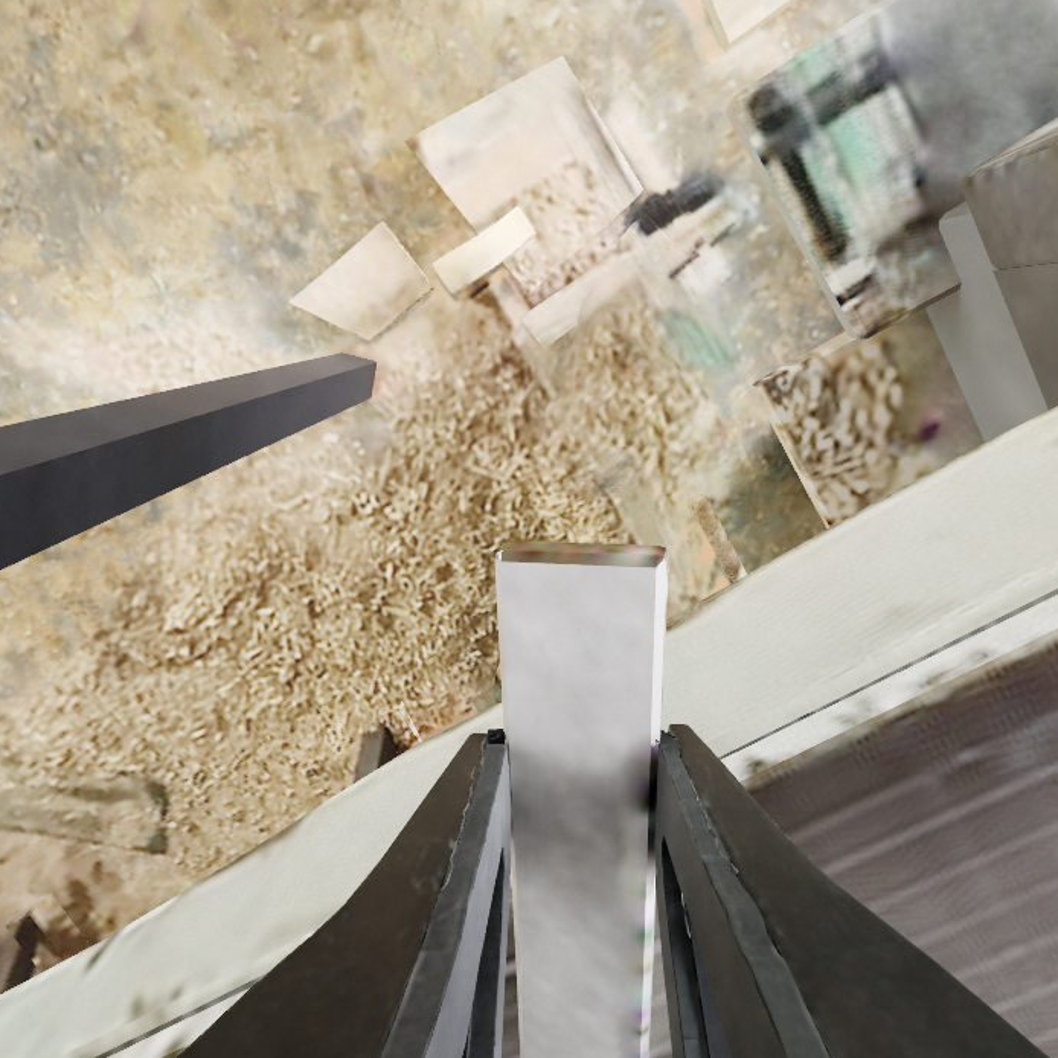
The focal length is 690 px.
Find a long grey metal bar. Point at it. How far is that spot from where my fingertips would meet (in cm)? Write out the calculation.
Where the fingertips would meet: pixel (580, 767), depth ≈ 9.4 cm
Long grey metal bar: pixel (596, 650), depth ≈ 8.2 cm
Ahead = object depth − fingertip depth = 8.2 − 9.4 = -1.2 cm
Right of the fingertips ≈ 0.2 cm
Down from the fingertips ≈ -1.8 cm
Total distance = √(ahead² + right² + down²) = √((-1.2)² + 0.2² + (-1.8)²) = 2.2 cm
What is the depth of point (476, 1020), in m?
0.073
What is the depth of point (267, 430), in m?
0.690
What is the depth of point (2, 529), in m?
0.372
